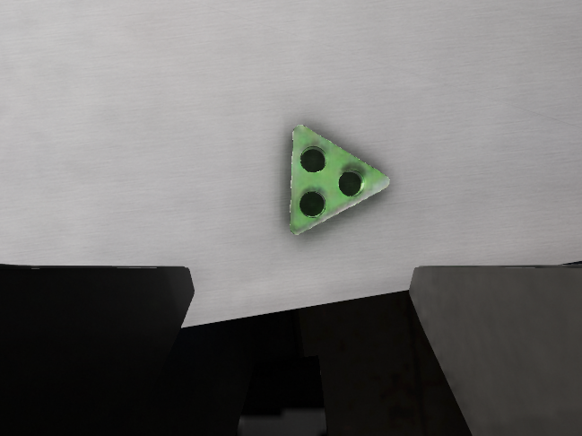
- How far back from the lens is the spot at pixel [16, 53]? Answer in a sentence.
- The estimated depth of the spot at pixel [16, 53] from the camera is 16.0 cm.
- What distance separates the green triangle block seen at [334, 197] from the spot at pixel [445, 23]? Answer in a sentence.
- The real-world distance between the green triangle block seen at [334, 197] and the spot at pixel [445, 23] is approximately 10.6 cm.
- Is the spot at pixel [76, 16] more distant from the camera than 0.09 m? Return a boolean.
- true
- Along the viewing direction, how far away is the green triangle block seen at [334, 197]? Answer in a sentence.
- Measured from the camera, the green triangle block seen at [334, 197] is 15.1 cm away.
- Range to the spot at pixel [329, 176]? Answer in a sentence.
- From where the picture was taken, the spot at pixel [329, 176] is about 15.0 cm away.
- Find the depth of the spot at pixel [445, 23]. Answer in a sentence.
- The spot at pixel [445, 23] is at a depth of 15.1 cm.
